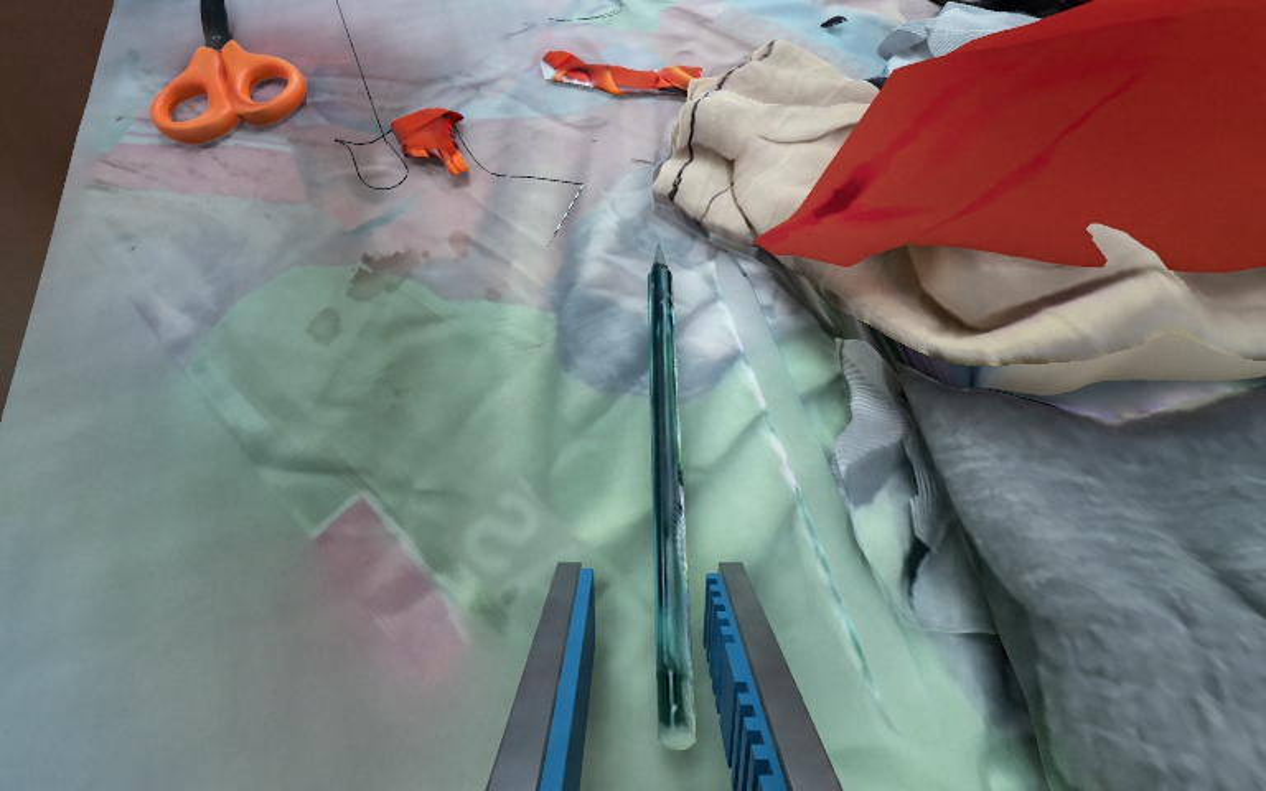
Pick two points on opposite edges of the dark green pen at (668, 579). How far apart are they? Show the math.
True size ≈ 13.1 cm
Edges: (652, 267), (678, 749)
Size in the image = √((678 - 652)² + (749 - 267)²) = 483 px
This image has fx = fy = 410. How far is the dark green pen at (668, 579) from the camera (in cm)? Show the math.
Distance from the camera = focal length × true size / size in the image = 410 × 13.1 / 483 = 11.1 cm
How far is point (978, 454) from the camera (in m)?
0.101
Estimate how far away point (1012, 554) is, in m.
0.088
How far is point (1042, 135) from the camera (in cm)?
9.9
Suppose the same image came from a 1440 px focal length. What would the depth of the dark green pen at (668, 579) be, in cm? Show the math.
Distance from the camera = focal length × true size / size in the image = 1440 × 13.1 / 483 = 39.1 cm
